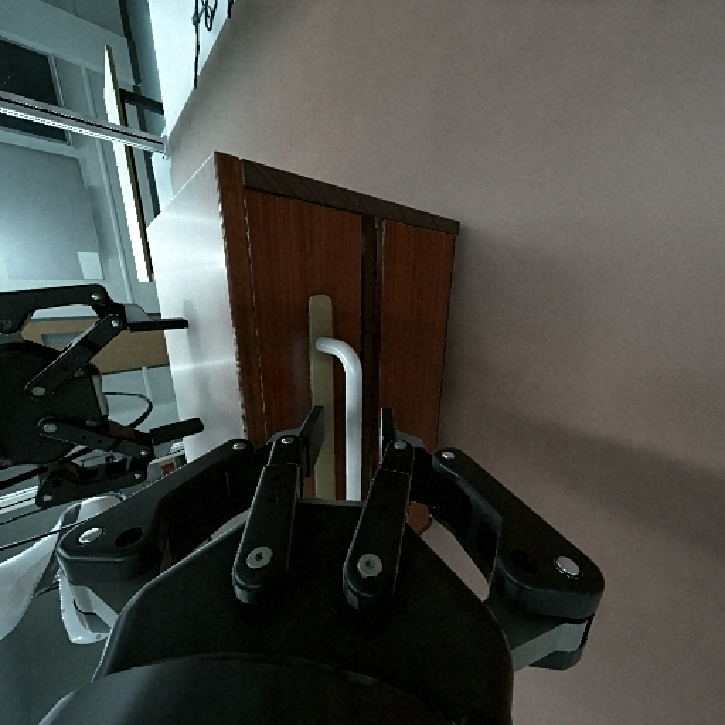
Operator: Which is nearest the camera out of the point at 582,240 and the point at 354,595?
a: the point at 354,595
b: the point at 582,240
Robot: a
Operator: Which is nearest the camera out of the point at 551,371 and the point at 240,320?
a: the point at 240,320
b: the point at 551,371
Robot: a
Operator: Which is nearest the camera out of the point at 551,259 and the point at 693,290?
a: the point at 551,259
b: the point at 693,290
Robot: b
